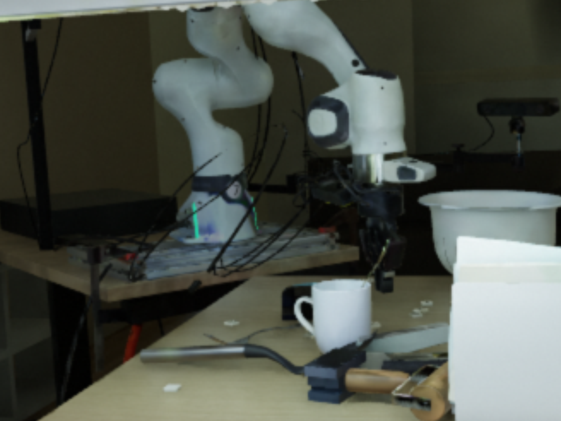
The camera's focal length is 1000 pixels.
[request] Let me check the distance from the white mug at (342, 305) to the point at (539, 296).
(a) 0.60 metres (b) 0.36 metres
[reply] (b) 0.36 metres
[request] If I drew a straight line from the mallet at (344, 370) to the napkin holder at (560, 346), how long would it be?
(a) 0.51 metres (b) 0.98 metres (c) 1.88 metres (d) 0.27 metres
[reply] (d) 0.27 metres
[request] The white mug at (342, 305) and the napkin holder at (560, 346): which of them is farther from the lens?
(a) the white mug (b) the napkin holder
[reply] (a) the white mug
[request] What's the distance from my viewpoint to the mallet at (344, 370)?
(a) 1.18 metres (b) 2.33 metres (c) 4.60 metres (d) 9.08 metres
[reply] (a) 1.18 metres
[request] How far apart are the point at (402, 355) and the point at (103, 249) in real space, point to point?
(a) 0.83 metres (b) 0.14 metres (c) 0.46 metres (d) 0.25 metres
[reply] (a) 0.83 metres
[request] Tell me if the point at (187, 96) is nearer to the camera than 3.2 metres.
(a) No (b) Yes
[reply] (b) Yes
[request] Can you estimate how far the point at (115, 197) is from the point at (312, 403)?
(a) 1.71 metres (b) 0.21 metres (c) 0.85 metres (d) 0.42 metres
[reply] (a) 1.71 metres
